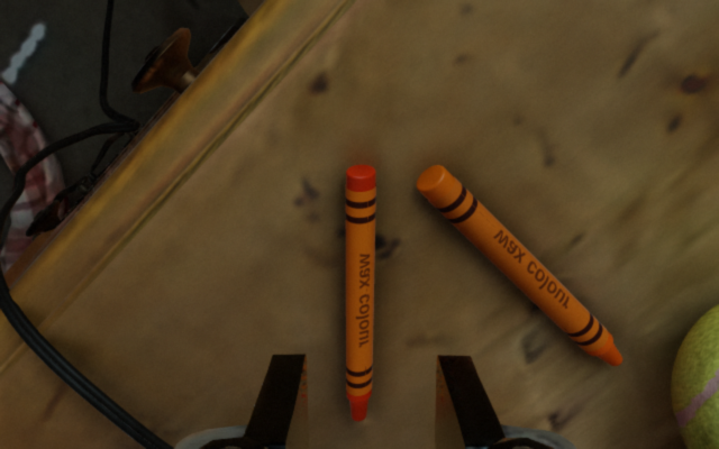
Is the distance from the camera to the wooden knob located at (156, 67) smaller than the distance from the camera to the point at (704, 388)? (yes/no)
no
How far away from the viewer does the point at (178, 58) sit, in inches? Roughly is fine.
10 inches
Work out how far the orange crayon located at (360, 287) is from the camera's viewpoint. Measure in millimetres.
191 millimetres
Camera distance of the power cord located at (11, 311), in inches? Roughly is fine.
8 inches
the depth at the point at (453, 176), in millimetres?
179 millimetres
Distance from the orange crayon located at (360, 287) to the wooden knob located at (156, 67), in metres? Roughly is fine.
0.12 metres
